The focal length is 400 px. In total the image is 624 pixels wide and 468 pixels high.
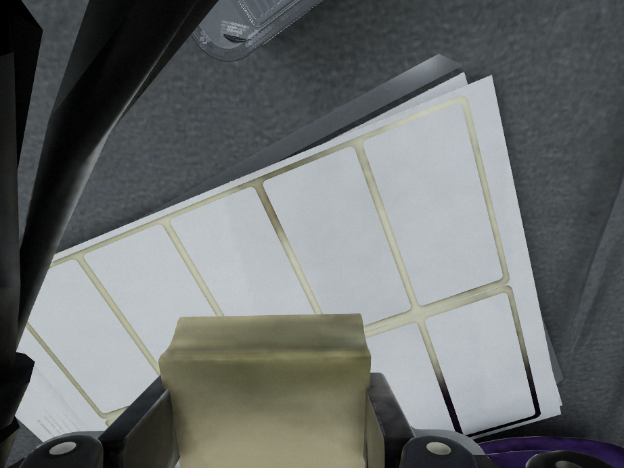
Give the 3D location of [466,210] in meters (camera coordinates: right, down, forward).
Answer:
(0.077, -0.012, 0.198)

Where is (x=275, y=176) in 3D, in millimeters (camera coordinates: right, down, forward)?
(-17, -27, 188)

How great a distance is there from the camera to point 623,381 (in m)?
0.251

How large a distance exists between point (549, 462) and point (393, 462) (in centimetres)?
2.6

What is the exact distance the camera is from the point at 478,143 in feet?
0.608

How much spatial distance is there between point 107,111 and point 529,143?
209mm

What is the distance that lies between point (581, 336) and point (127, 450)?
253mm

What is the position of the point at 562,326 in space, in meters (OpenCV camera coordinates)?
(0.143, 0.053, 0.230)

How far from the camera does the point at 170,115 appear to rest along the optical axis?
0.596 ft

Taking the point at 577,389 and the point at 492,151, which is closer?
the point at 492,151

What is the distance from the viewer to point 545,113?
0.614 feet

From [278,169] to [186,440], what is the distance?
0.120 metres

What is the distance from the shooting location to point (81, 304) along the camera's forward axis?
21.1 centimetres

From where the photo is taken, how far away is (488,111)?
7.09 inches

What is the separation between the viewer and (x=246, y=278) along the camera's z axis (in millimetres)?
208

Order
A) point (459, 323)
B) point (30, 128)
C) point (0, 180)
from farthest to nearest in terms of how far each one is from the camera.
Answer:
point (459, 323) → point (30, 128) → point (0, 180)

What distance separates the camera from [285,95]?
0.180 metres

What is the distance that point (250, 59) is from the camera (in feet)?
0.571

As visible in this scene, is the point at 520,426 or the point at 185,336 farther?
the point at 520,426

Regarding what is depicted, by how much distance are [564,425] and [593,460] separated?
9.90 inches

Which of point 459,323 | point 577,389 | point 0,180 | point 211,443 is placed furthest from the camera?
point 577,389

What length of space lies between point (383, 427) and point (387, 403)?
1.1cm
